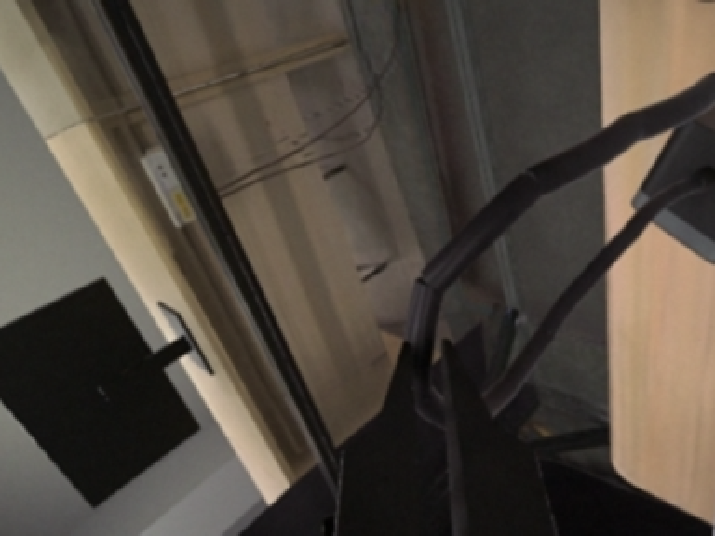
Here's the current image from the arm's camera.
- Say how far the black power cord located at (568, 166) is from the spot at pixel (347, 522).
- 3.1 inches
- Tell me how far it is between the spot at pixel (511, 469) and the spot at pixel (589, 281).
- 5.0 inches
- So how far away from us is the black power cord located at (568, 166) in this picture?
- 3.8 inches
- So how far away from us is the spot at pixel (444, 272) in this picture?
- 3.9 inches
